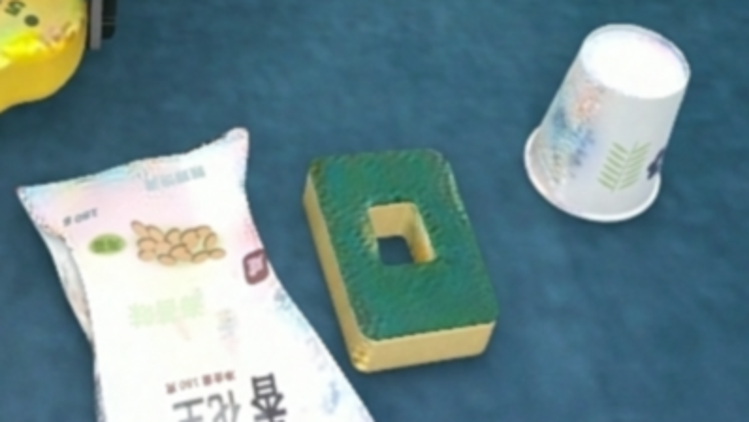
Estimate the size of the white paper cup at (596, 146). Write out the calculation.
Real size ~ 10.3 cm
Edge pixels: (578, 216), (630, 24)
Size in the image = sqrt((630 - 578)**2 + (216 - 24)**2) = 199 px
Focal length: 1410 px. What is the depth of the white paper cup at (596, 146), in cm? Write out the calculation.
Depth = focal length * real size / size in the image = 1410 * 10.3 / 199 = 73.0 cm
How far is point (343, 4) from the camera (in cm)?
82.7
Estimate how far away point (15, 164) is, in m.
0.722
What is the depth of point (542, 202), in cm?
74.7
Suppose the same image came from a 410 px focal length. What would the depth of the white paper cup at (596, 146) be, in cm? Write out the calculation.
Depth = focal length * real size / size in the image = 410 * 10.3 / 199 = 21.2 cm
